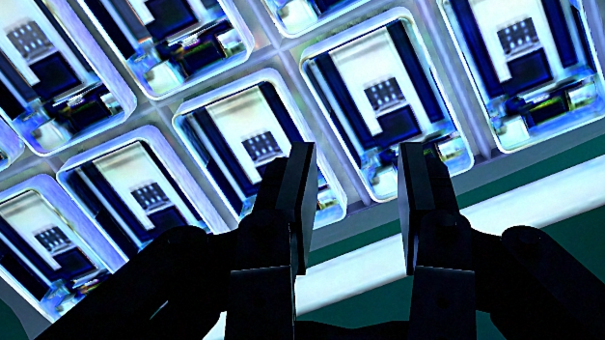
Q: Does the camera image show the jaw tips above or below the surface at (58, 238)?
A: above
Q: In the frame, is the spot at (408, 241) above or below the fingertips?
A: below
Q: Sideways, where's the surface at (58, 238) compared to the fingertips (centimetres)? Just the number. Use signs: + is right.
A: -21.0
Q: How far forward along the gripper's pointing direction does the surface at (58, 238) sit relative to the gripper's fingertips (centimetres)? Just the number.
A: 15.9
